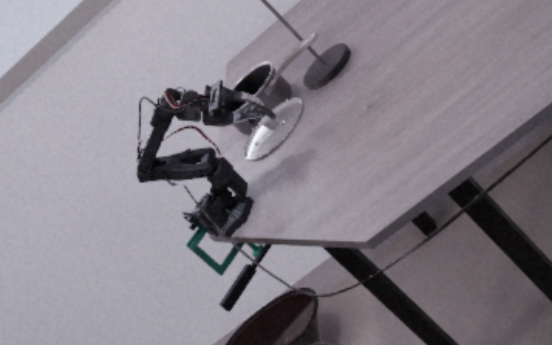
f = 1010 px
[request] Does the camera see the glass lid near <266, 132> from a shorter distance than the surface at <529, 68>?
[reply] No.
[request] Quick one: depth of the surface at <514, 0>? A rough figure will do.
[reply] 169 cm.
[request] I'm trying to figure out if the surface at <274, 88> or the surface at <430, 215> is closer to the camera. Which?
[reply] The surface at <274, 88>.
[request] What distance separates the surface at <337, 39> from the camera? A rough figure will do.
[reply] 216 cm.
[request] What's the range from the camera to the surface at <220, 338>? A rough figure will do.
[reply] 309 cm.
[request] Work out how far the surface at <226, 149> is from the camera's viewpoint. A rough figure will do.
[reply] 219 cm.
